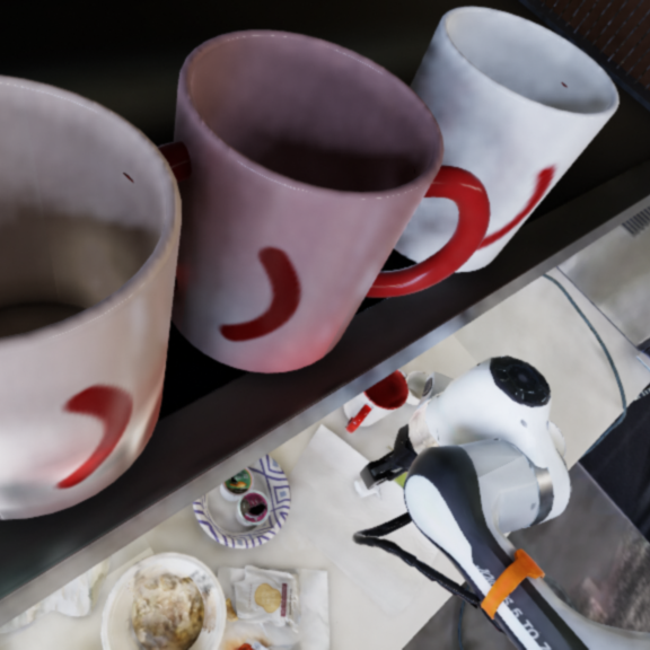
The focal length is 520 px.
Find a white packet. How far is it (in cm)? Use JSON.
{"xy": [281, 595], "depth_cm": 76.1}
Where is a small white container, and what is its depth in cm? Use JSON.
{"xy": [254, 508], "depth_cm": 78.5}
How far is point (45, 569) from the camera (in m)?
0.154
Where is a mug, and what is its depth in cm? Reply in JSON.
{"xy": [277, 112], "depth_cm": 19.8}
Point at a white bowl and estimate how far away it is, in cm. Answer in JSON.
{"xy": [112, 639], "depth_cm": 64.7}
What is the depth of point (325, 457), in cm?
90.5
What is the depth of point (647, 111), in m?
0.471
